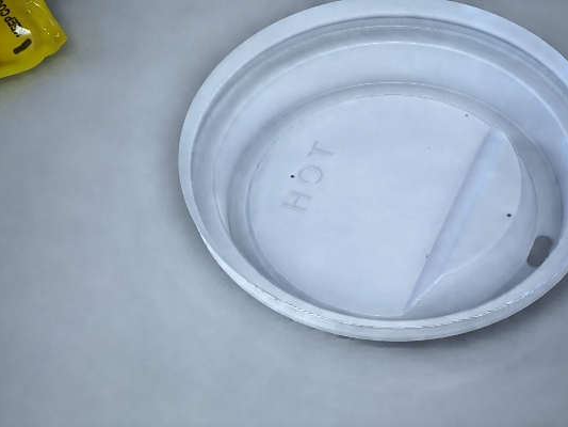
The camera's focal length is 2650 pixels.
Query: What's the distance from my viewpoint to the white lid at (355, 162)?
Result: Around 58.9 cm.
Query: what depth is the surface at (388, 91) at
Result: 60.4 cm from the camera.
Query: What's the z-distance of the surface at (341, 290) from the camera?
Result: Approximately 56.7 cm.
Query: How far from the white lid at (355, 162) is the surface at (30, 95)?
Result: My estimate is 7.8 cm.
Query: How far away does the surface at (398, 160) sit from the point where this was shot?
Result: Roughly 58.9 cm from the viewpoint.
